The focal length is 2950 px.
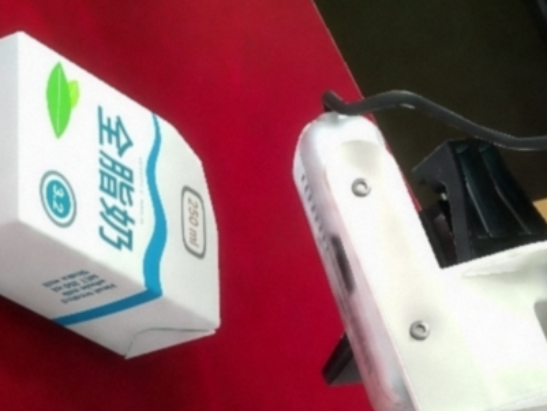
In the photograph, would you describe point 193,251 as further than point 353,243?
Yes

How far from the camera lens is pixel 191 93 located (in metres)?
1.064

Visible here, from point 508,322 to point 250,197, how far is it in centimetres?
27.2

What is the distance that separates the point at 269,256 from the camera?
1083 millimetres

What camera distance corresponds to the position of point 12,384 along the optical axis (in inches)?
36.59

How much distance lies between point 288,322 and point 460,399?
28.4 cm

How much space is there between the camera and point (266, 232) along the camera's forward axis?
42.74 inches

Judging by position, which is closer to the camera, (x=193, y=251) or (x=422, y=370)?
(x=422, y=370)

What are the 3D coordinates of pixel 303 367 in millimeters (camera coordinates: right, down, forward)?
(11, 60, 1085)

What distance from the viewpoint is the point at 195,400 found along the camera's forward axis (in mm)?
1018

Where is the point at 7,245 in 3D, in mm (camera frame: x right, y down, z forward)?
(-81, 12, 895)

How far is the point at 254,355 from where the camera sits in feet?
3.470

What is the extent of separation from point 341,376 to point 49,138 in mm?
126

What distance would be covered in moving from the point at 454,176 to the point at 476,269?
0.084 m

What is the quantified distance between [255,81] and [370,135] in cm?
27.3

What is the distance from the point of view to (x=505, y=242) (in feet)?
2.940

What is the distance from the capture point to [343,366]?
37.12 inches

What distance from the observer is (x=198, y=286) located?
95.6cm

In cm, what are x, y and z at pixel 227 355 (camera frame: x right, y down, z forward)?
(-1.6, 5.3, 104.2)

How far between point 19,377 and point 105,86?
96mm
